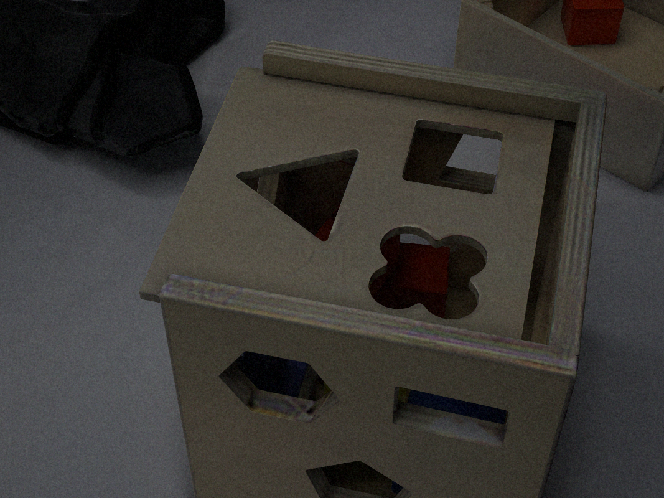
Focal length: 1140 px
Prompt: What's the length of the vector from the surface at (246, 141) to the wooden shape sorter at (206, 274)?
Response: about 0.069 m

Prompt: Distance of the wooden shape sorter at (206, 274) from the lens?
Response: about 0.401 m

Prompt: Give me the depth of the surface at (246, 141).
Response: about 0.445 m

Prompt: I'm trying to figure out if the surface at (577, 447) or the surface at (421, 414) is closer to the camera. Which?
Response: the surface at (421, 414)

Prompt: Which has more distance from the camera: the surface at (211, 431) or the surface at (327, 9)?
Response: the surface at (327, 9)

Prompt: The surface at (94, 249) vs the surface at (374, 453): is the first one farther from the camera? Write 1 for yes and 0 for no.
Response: 1

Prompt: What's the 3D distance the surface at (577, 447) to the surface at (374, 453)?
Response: about 0.126 m

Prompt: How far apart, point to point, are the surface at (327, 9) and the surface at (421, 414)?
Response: about 0.373 m

